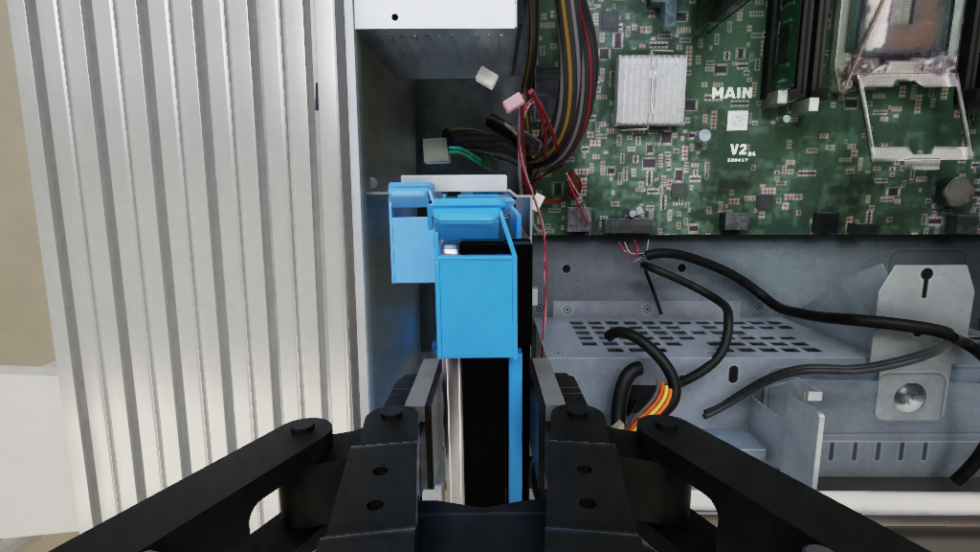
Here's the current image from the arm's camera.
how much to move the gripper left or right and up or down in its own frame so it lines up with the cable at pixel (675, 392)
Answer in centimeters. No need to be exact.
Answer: right 9 cm, then down 4 cm
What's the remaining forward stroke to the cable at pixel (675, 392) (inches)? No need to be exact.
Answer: 3 in
